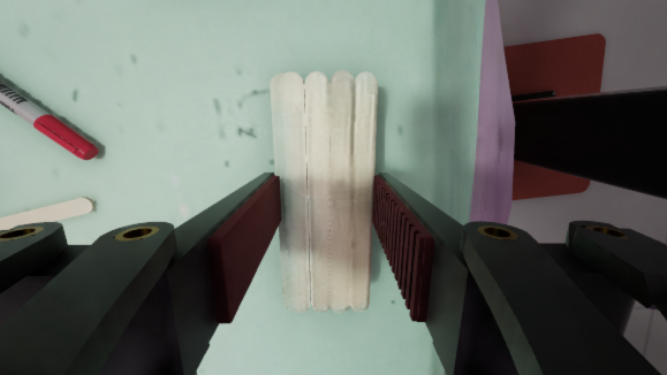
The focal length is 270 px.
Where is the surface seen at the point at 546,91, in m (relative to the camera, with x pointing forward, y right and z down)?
(0.789, 0.623, -0.281)

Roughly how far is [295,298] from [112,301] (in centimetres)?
11.5

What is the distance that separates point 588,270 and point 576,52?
1.058m

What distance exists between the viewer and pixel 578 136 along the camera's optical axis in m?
0.521

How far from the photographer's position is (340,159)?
117 mm

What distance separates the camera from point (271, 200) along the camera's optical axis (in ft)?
0.342

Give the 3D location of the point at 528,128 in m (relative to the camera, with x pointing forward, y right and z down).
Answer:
(0.663, 0.478, -0.146)

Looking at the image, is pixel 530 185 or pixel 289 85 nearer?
pixel 289 85

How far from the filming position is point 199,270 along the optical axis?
53 millimetres

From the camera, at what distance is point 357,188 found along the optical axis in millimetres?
121

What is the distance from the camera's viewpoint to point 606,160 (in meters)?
0.470

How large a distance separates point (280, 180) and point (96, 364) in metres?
0.099

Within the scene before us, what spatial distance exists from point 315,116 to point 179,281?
0.083 metres

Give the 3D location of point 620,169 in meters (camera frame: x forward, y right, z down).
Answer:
(0.448, 0.478, -0.030)

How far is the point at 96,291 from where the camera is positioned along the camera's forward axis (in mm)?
30

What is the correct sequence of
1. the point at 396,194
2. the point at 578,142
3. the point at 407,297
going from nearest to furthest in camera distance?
1. the point at 407,297
2. the point at 396,194
3. the point at 578,142

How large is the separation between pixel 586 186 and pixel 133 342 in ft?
3.882

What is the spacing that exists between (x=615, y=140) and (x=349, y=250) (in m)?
0.575

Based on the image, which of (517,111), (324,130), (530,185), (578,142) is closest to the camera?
(324,130)

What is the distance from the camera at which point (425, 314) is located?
6.1 cm

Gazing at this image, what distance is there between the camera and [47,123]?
0.460ft

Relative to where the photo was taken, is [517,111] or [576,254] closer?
[576,254]

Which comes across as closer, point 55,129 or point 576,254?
point 576,254
